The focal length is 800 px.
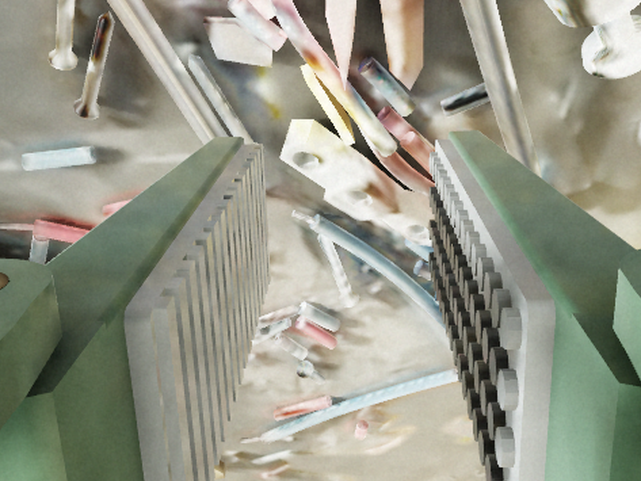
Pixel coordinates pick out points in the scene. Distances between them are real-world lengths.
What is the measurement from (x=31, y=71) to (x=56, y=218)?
0.132 ft

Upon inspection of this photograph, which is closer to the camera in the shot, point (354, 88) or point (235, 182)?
point (235, 182)

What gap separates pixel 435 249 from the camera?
11.2 centimetres

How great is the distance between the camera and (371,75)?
0.148 meters

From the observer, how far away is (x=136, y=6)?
135 millimetres

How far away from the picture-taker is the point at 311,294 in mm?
201

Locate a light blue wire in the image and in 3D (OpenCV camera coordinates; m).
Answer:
[351,403], at (0.009, 0.048, 0.233)

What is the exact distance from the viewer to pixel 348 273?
194 millimetres

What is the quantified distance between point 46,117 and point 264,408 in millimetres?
116

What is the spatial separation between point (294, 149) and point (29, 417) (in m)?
0.116

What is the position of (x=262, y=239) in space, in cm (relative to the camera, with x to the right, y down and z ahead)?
(-0.9, 0.0, 11.8)

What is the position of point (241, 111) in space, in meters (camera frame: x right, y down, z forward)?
(-0.016, -0.025, 0.160)

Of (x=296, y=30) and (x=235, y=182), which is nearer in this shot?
(x=235, y=182)

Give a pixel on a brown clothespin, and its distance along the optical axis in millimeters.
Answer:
[401,26], 134 millimeters

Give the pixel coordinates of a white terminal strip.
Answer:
(393,205)

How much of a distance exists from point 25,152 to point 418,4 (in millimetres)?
88

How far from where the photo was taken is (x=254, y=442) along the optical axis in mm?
256

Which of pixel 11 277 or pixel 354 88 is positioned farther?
pixel 354 88

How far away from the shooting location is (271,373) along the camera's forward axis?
22.7 cm

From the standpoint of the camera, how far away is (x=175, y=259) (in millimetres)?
68
